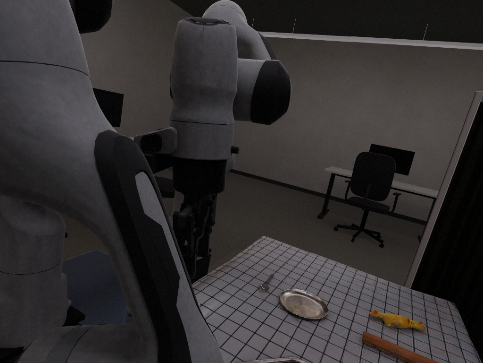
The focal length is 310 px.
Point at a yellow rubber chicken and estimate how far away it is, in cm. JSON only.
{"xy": [398, 319], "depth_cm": 84.8}
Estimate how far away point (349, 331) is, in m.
0.798
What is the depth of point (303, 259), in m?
1.196
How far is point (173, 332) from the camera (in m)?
0.221
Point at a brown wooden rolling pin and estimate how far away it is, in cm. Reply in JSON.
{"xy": [381, 342], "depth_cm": 74.1}
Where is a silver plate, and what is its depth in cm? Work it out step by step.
Pixel: (302, 299)
Edges: (279, 294), (327, 313)
Apparent size = √((327 - 279)² + (313 - 294)²) = 52 px
Real size ≈ 13.8 cm
Distance from the camera = focal length · real size / apparent size = 310 · 13.8 / 52 = 82.3 cm
